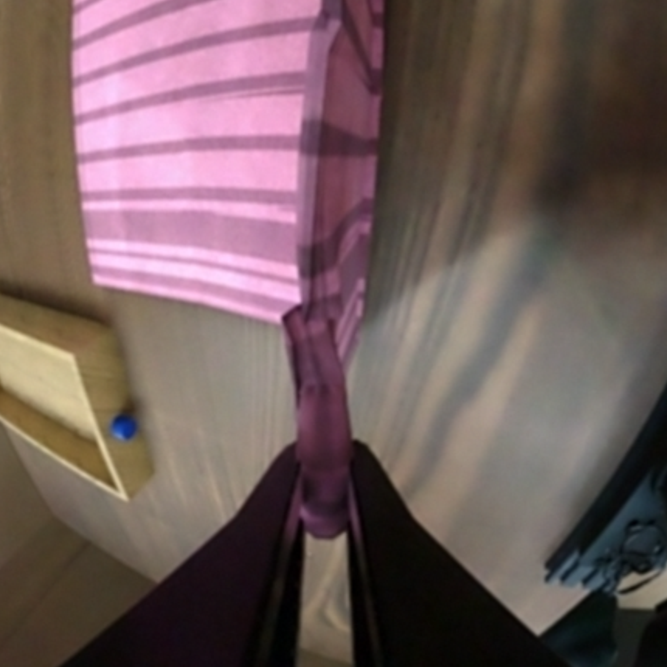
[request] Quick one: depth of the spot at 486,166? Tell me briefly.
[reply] Roughly 152 millimeters.
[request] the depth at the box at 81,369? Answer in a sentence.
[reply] The box at 81,369 sits about 246 millimeters away.
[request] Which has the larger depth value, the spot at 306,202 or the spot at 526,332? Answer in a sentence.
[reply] I think the spot at 526,332.
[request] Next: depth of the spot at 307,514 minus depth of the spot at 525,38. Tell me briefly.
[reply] Around -40 millimeters, I think.
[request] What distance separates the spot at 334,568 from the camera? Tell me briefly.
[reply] Estimated at 325 millimeters.
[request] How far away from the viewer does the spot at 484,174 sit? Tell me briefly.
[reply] Around 153 millimeters.
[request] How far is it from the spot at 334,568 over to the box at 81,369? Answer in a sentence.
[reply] It comes to 271 millimeters.
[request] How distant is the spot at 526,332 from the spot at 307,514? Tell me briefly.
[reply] Close to 143 millimeters.
